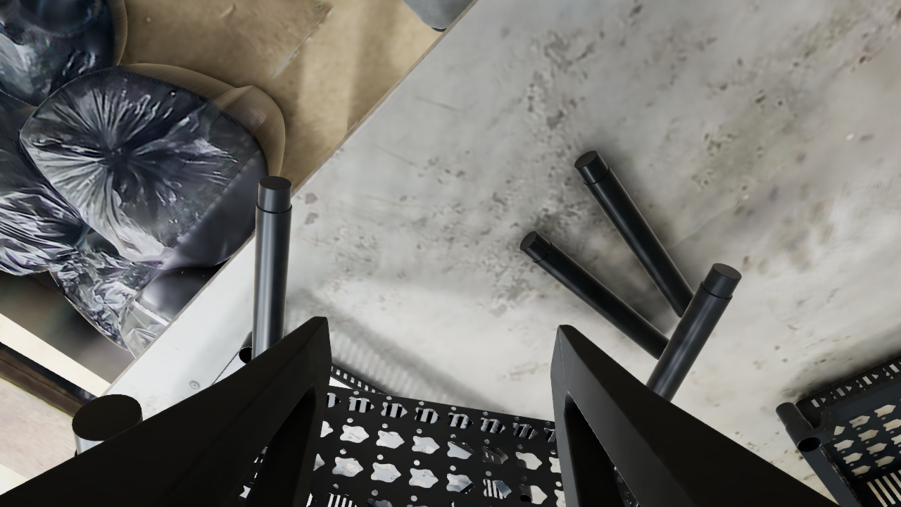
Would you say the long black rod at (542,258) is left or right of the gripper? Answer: Right, I think.
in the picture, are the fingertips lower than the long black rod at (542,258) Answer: Yes.
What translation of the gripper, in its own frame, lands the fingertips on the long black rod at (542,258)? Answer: Move 5.8 cm to the right, 10.4 cm down and 20.1 cm forward.
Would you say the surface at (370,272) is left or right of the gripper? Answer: Left, I think.
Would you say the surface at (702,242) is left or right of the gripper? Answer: Right, I think.
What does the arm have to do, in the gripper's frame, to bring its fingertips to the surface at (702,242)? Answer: Using the gripper's own axes, the move from the fingertips to the surface at (702,242) is 16.5 cm to the right, 10.2 cm down and 21.8 cm forward.
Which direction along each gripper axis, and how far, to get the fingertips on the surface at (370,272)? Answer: Using the gripper's own axes, the move from the fingertips to the surface at (370,272) is 5.5 cm to the left, 12.7 cm down and 21.8 cm forward.
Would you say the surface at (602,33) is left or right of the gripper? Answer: Right, I think.
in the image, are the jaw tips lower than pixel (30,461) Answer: No.
